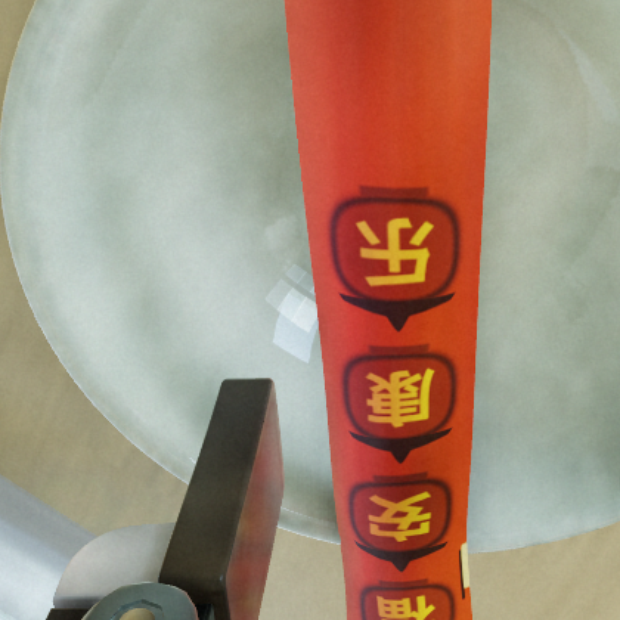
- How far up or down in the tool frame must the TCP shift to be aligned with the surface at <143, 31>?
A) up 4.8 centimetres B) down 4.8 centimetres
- A)
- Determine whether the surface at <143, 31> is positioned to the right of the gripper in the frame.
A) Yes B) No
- B)
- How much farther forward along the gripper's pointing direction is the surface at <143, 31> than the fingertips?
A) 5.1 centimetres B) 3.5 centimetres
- B)
